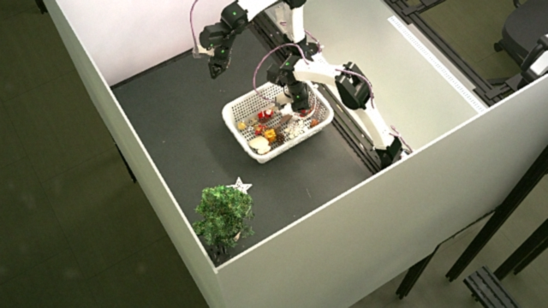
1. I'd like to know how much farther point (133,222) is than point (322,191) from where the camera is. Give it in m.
0.77m
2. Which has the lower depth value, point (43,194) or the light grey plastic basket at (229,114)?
The light grey plastic basket at (229,114)
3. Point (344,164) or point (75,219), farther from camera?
Point (75,219)
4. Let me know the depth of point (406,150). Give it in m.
2.16m
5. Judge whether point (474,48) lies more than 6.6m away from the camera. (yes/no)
No
